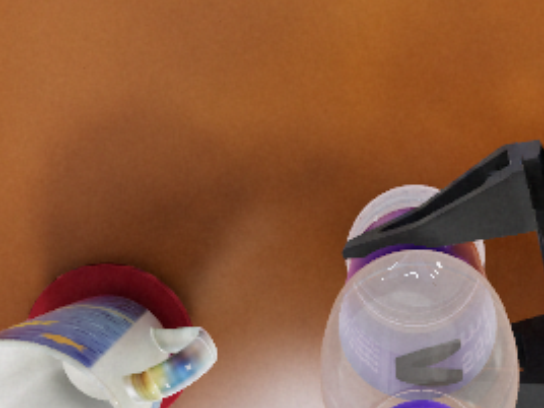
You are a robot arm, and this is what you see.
how far away is the clear water bottle @ [380, 335] from the camera in this shot
Report lengths in m. -> 0.228 m.
For this photo, is the surface at [116, 309] or the surface at [522, 224] closer to the camera? -> The surface at [522, 224].
Distance of the surface at [72, 283] relative to the surface at [116, 309], in m? -> 0.044 m.
From this vantage point, how far off is the surface at [72, 283], in m? -> 0.438 m.
Distance of the surface at [134, 360] from the lens, in m? -> 0.367 m.
what is distance of the surface at [118, 358] to the camera
Report lengths in m. -> 0.354 m.
please estimate depth for the surface at [510, 224]
Report lengths in m. -> 0.271 m.
If I'm looking through this camera, how far away is the surface at [175, 386], in m? -> 0.327 m.
